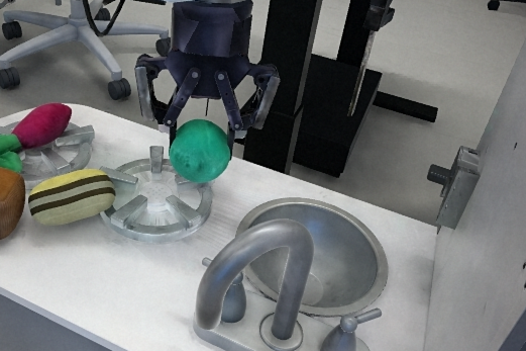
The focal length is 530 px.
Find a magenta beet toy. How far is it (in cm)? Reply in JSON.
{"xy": [58, 114], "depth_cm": 63.5}
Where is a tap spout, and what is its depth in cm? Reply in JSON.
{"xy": [300, 262], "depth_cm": 40.0}
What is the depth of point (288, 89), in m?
0.858
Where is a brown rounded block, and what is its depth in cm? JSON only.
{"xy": [0, 198], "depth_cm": 52.3}
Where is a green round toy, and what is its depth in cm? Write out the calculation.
Location: (203, 153)
Edge pixels: (187, 179), (213, 123)
Apparent size = sqrt((213 - 187)^2 + (179 - 123)^2) = 62 px
Actual size ≈ 6.5 cm
Depth = focal length * actual size / apparent size = 530 * 6.5 / 62 = 55.6 cm
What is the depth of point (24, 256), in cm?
53.0
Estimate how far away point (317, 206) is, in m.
0.629
